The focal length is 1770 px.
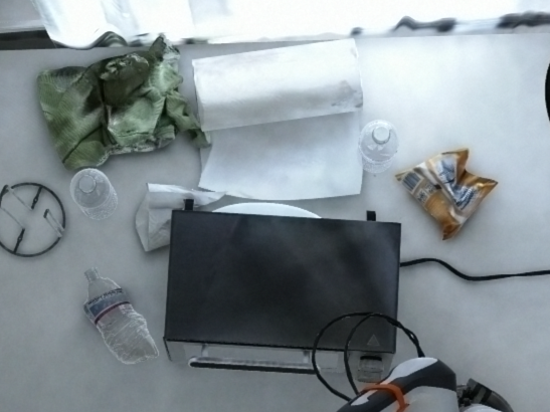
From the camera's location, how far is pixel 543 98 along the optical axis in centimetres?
297.2

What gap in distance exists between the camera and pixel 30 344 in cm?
291.4

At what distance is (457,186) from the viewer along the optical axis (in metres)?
2.903

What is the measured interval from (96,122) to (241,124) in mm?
245

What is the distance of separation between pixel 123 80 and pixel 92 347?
0.444m

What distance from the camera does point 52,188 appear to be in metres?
2.952

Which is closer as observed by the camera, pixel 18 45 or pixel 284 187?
pixel 284 187

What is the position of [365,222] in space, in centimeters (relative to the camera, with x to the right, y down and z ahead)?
(14.0, 2.6, 273.4)

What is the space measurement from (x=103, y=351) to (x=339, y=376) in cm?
39.2

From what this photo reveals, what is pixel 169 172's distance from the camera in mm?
2955

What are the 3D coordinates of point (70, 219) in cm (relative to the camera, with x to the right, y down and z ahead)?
(-34.1, 2.3, 294.4)

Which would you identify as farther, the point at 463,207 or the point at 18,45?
the point at 18,45

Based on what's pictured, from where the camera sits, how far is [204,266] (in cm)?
272.4

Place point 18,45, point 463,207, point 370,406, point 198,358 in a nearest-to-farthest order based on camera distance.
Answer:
point 370,406, point 198,358, point 463,207, point 18,45

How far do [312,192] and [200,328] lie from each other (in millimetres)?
344

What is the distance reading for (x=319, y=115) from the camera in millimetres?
2907

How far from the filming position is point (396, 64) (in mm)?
2981
